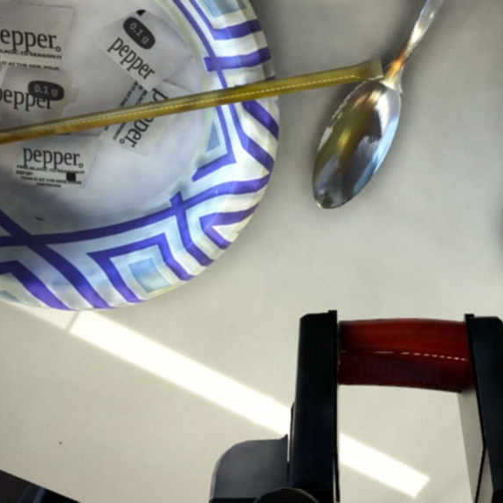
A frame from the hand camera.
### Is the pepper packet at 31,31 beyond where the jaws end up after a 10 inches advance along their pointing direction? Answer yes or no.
No

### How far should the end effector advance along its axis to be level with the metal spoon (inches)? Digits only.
6.1

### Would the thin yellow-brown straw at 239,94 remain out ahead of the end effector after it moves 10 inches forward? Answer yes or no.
No

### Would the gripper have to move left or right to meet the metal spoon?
left

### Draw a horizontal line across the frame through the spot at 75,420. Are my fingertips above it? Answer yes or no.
Yes

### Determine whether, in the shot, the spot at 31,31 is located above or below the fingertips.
Above

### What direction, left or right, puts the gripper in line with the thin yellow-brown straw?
left

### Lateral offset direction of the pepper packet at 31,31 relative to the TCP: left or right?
left

